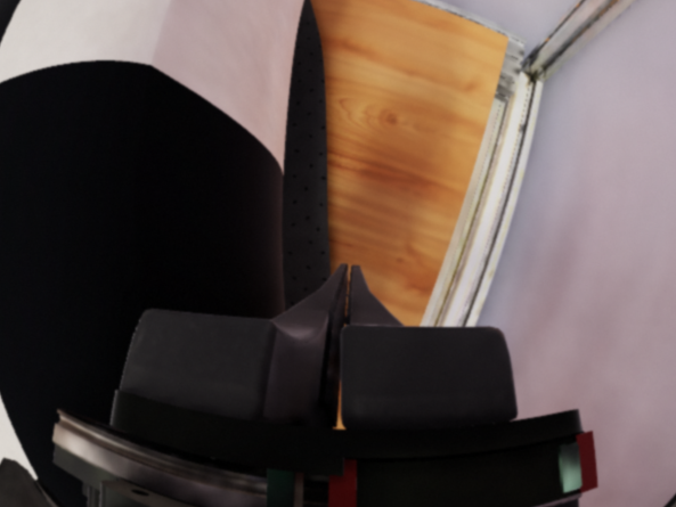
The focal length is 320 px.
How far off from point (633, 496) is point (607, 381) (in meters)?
0.063

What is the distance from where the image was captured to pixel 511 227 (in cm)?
29.4

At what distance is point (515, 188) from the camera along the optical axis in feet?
0.962

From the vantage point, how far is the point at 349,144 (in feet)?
0.855

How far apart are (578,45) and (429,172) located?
0.220m

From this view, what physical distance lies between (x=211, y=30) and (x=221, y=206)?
5.5cm

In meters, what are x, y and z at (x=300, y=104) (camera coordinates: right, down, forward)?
(-0.035, -0.130, 0.254)

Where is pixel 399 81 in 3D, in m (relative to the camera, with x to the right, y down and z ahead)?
(0.053, -0.159, 0.257)

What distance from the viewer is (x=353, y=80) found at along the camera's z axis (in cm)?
26.0

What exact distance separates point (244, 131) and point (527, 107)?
0.347 m

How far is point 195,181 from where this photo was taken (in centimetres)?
7.8

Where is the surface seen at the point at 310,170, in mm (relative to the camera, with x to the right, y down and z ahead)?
(-23, -68, 253)

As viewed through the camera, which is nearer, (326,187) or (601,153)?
(601,153)

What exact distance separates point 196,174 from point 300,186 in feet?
0.586

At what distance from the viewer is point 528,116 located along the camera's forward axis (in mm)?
297

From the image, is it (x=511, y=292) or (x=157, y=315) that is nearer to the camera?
(x=157, y=315)

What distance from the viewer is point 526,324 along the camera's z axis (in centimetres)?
20.7

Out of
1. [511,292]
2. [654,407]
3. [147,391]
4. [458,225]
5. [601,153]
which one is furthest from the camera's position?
[458,225]

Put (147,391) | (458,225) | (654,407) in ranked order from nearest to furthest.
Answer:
(147,391), (654,407), (458,225)

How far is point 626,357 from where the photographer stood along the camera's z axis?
9.9 centimetres

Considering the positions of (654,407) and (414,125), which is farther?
(414,125)

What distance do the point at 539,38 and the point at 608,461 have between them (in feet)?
1.327

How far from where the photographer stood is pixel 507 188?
0.993 ft
